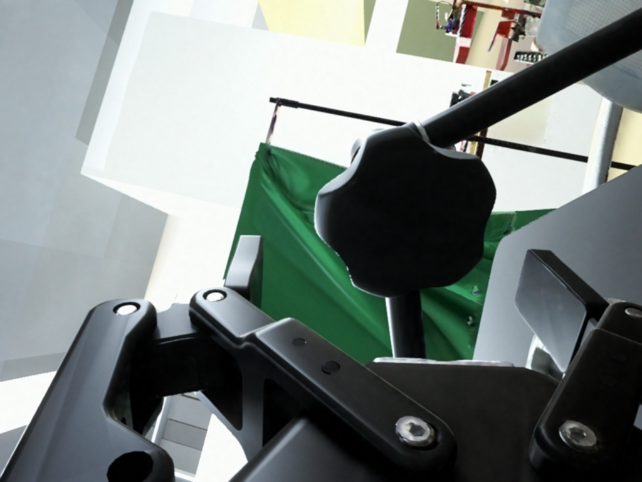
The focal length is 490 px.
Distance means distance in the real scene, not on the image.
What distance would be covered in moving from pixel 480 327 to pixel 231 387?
2.963 ft

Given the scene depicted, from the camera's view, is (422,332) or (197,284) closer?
(197,284)

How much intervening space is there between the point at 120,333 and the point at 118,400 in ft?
0.06

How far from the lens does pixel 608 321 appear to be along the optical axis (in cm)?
11.2

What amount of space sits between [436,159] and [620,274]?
35.5 cm

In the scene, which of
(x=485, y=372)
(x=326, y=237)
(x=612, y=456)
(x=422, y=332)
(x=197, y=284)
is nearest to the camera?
(x=612, y=456)

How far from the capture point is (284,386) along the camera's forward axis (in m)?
0.09

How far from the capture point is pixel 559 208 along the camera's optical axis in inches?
25.72

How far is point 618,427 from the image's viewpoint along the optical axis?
2.99 inches

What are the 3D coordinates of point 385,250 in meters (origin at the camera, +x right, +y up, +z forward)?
(0.026, -0.004, 0.197)

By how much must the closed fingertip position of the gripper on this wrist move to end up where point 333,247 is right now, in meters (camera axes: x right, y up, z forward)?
(-0.018, 0.001, 0.025)

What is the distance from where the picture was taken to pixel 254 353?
0.09m

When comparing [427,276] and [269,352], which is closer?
[269,352]

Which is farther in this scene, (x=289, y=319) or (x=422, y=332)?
(x=422, y=332)

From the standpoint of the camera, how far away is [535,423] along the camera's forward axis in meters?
0.08

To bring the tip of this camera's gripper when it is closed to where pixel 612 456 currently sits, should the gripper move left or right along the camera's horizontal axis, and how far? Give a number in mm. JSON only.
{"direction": "right", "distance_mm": 19}

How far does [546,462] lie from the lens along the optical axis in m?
0.07

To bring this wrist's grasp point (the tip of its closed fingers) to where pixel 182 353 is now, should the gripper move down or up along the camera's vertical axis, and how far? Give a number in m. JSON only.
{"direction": "down", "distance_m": 0.021}

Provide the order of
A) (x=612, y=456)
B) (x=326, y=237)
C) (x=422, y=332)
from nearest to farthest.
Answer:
1. (x=612, y=456)
2. (x=326, y=237)
3. (x=422, y=332)

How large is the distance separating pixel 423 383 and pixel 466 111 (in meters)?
0.21

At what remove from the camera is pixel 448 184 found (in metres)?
0.19

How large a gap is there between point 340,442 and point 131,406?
5.6 centimetres

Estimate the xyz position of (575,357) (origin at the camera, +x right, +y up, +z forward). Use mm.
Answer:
(49, -22, 93)

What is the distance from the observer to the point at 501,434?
0.08 m

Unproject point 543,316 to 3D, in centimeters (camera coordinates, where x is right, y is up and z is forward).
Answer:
(6.7, -2.3, 14.6)

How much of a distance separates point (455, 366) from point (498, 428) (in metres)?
0.02

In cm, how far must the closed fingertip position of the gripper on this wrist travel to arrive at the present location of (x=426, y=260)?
3.3
